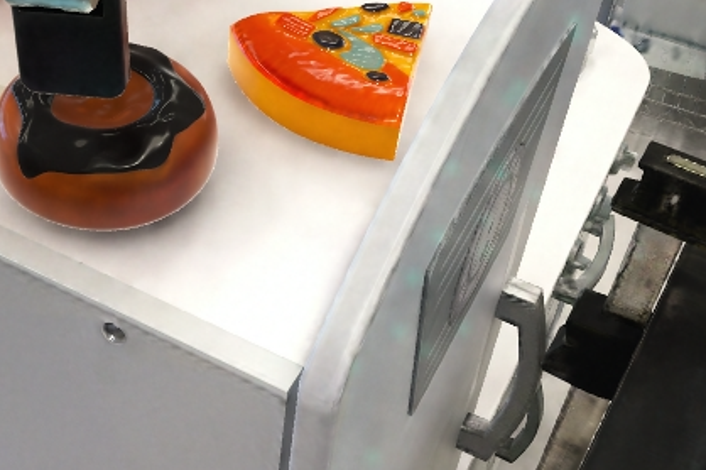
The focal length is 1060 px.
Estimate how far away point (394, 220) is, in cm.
23.8
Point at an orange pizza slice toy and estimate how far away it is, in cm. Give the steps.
Position in the image: (358, 60)
Edge pixels: (228, 46), (413, 83)
Apparent size = √((413 - 228)² + (83 - 46)²) = 189 px
True size ≈ 5.8 cm
Depth = focal length · true size / apparent size = 1060 · 5.8 / 189 = 32.5 cm
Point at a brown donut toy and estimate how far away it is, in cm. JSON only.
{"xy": [169, 154], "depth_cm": 26.7}
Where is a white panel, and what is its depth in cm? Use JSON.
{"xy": [391, 360], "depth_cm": 27.6}
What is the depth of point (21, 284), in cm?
26.8
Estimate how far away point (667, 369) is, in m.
0.390
